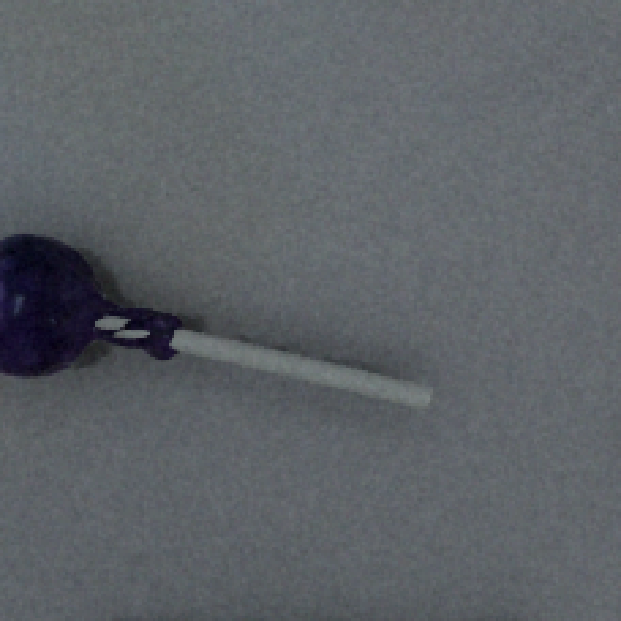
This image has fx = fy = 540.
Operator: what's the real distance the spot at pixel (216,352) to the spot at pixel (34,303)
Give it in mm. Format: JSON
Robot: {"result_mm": 30}
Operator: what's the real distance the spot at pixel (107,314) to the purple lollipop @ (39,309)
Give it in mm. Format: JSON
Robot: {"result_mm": 11}
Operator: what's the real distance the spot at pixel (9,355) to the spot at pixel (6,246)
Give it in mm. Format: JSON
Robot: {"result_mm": 18}
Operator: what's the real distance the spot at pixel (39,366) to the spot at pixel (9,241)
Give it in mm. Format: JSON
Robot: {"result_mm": 22}
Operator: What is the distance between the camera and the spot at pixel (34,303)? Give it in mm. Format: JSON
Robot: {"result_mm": 78}
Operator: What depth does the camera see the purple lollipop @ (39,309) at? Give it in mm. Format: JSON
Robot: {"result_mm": 79}
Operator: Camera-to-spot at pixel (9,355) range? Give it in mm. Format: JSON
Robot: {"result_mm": 79}
